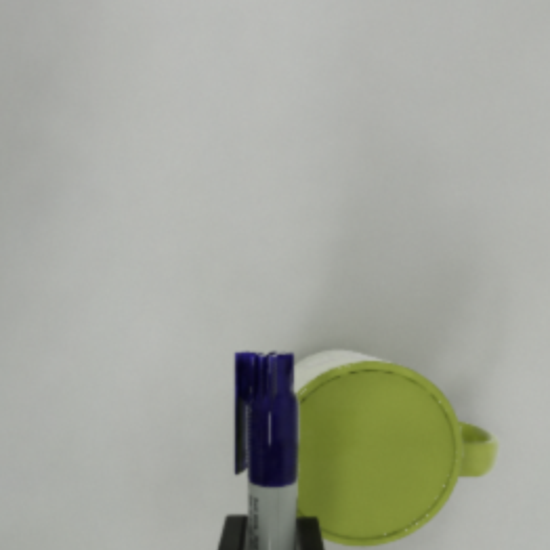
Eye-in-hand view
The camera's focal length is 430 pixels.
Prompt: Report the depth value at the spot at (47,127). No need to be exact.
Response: 29 centimeters

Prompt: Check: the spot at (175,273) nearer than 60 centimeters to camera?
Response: Yes

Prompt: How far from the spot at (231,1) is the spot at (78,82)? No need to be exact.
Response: 9 centimeters

